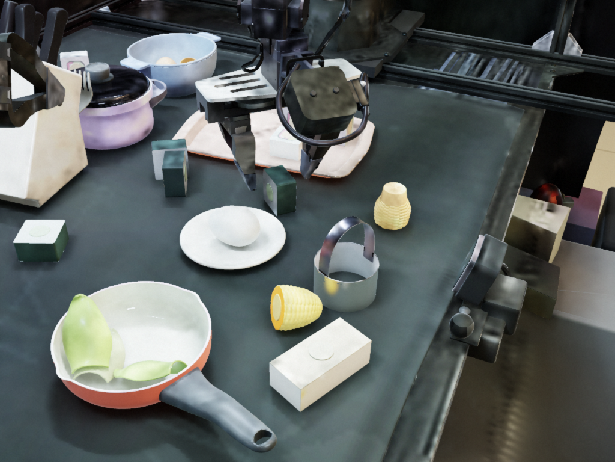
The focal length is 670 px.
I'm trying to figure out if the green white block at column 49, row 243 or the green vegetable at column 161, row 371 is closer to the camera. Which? The green vegetable.
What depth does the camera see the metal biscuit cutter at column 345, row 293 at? 55.2cm.
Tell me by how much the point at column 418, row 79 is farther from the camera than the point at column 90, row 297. 43.5cm.
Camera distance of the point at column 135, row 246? 63.1cm.
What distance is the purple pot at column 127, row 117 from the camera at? 76.3cm.
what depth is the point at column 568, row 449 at 107.3cm.
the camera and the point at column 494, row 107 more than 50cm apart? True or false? True.
